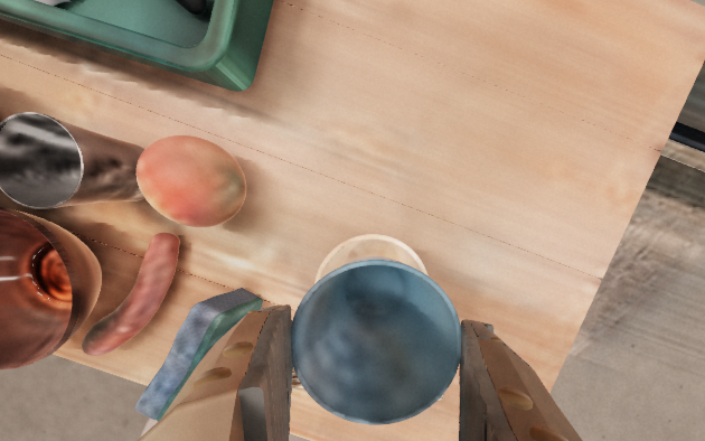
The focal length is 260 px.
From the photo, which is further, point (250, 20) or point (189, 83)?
point (189, 83)

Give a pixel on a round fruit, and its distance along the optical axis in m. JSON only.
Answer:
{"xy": [188, 185], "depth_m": 0.214}

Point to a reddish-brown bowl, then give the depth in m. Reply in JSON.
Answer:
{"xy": [9, 254], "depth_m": 0.297}

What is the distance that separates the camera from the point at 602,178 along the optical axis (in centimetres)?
25.6

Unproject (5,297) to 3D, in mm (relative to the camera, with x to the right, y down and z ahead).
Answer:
(-356, 81, 296)

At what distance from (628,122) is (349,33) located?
30.7 cm

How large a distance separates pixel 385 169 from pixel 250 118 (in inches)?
5.99

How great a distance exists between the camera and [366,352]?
165 mm

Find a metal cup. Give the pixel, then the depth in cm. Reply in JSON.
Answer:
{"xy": [77, 169], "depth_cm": 27.4}

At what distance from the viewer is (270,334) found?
74mm

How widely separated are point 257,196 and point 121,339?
203 mm

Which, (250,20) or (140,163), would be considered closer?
(140,163)

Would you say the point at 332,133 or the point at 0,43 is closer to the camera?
the point at 332,133

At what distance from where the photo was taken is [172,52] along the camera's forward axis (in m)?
0.206

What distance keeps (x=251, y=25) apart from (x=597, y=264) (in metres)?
0.426

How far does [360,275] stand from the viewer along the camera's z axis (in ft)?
0.647

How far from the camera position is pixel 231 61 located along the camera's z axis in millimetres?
235

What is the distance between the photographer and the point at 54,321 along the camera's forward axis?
0.973 feet

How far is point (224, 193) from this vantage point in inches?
9.38

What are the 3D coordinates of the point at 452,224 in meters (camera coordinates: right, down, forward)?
(0.111, 0.005, 0.273)
